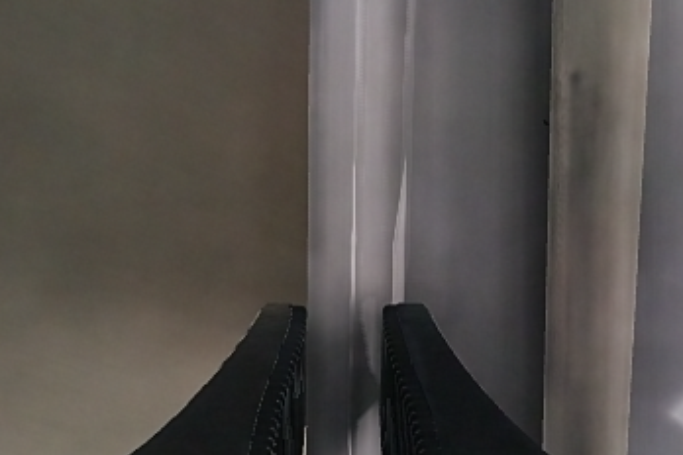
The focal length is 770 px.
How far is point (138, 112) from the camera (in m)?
0.236
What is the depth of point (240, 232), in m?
0.254
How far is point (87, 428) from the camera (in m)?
0.256
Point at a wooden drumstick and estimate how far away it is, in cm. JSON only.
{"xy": [601, 46], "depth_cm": 11.3}
